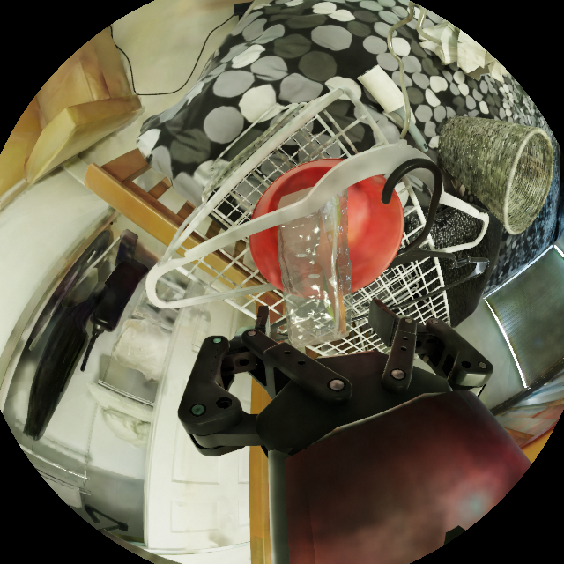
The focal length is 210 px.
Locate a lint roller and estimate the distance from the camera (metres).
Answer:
[382, 93], 0.279 metres

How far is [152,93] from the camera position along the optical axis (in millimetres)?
727

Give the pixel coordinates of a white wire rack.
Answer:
(305, 103)

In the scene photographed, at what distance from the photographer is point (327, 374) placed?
7.4cm

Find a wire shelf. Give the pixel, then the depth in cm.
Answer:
[339, 92], 10.5 cm

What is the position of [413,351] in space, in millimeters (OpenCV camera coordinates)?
(60, 31, 80)

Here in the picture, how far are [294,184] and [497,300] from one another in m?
1.47

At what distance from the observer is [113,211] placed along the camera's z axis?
1.06m

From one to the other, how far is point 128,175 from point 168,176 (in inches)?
4.40

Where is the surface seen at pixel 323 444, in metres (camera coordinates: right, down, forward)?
(0.009, 0.035, 0.036)

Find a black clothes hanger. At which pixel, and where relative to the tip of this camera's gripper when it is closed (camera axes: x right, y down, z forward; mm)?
[405, 254], offset (89, -48, 9)

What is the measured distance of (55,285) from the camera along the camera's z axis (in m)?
0.66

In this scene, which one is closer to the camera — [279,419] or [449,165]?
[279,419]

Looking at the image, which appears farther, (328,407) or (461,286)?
(461,286)

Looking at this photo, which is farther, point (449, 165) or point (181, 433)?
point (181, 433)

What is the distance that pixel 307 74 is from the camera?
306mm

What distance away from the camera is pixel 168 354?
1.01 m

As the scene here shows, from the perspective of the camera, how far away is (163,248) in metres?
1.58

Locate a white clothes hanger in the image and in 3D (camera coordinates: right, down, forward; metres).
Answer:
[328, 189], at (0.029, -0.058, 0.122)

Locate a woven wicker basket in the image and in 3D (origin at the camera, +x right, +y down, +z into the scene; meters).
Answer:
(450, 140), at (0.431, -0.361, 0.336)

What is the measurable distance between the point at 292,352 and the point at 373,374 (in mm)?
37

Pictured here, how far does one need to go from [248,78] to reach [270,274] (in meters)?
0.46

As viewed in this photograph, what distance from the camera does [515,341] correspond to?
0.63 m
